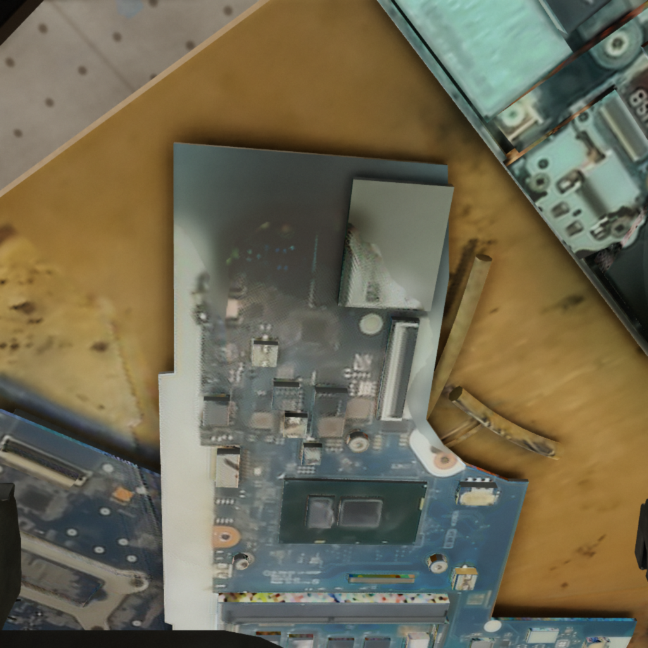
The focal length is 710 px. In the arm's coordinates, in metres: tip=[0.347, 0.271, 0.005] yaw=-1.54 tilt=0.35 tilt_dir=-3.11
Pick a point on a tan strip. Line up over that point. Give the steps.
Tan strip: pixel (453, 344)
Spot straight below the gripper: (328, 268)
Gap right in the image ~ 0.033 m
Gap up in the image ~ -0.023 m
Image right, in the arm's axes = (cos(yaw), sin(yaw)) = (cos(-1.54), sin(-1.54)) = (0.031, -1.000)
Image up, in the arm's axes = (-sin(yaw), cos(yaw)) = (1.000, 0.031)
Move = gap right * image right + gap up * image up = 0.033 * (0.031, -1.000) + (-0.023) * (1.000, 0.031) = (-0.022, -0.034) m
Goal = tip + move = (0.347, 0.271) + (-0.022, -0.034) = (0.325, 0.237) m
Distance to move = sqrt((-0.022)**2 + (-0.034)**2) = 0.040 m
Lined up already (within 0.02 m)? 0.040 >= 0.02, so no
